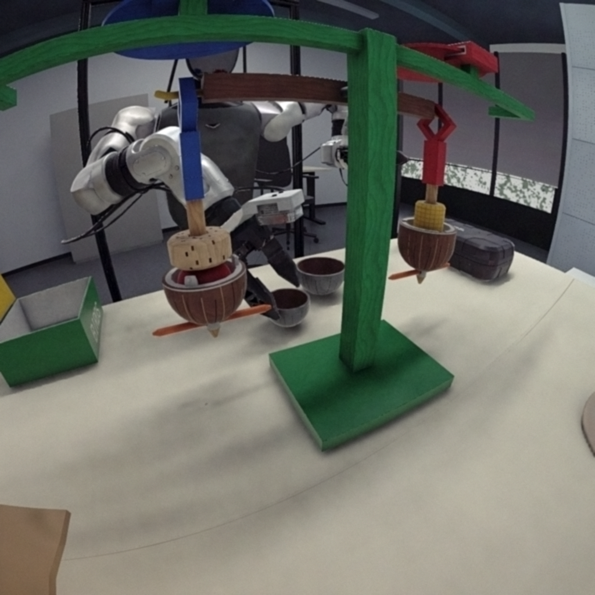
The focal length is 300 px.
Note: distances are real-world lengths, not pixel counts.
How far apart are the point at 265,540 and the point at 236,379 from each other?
0.167 meters

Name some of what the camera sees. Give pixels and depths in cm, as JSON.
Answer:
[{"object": "stand", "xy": [328, 369], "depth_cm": 28.0}, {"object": "green box", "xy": [31, 329], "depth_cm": 35.0}, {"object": "blue rod", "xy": [196, 176], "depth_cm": 18.9}, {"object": "light wooden disc", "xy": [197, 256], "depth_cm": 20.2}, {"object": "red-handled rod", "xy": [430, 173], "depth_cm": 28.4}]

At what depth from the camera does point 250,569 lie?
13.0cm

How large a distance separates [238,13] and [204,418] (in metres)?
0.326

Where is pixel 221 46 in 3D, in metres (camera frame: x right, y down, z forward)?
(-0.066, -0.219, 0.190)

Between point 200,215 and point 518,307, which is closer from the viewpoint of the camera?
point 200,215

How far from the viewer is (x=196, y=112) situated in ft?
0.532

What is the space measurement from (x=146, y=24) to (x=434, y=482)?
0.354 metres

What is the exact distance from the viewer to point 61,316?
37.5 centimetres

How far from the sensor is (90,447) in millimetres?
201

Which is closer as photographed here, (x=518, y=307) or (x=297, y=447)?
(x=297, y=447)

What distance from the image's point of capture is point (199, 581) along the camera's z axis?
0.119 m

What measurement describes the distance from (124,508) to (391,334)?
1.030ft

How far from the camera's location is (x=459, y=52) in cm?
17.8

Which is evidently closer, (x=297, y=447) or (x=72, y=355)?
(x=297, y=447)

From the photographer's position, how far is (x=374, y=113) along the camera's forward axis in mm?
171

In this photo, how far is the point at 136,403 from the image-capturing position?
10.06 inches

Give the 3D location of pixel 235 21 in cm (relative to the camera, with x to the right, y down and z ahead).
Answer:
(-3.6, -15.8, 11.7)
